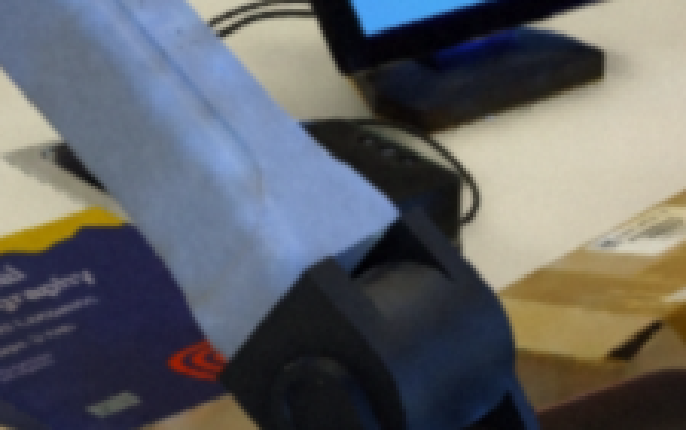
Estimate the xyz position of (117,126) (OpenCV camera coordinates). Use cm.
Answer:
(-7.6, -3.0, 110.0)

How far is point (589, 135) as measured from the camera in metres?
2.085

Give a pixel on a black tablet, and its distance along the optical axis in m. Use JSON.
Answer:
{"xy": [413, 4], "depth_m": 2.077}

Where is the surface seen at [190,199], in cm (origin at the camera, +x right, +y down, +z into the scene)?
(-5.1, -0.5, 109.0)

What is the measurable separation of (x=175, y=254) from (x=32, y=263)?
2.291 feet

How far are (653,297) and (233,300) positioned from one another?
65.2 centimetres

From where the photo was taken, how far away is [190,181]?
108.8 centimetres

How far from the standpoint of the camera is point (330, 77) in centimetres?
217.4

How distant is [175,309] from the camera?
5.685 ft

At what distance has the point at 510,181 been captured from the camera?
2016mm

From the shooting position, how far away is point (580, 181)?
6.617 feet

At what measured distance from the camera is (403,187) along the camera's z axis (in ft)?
5.987

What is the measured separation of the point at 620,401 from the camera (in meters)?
1.422
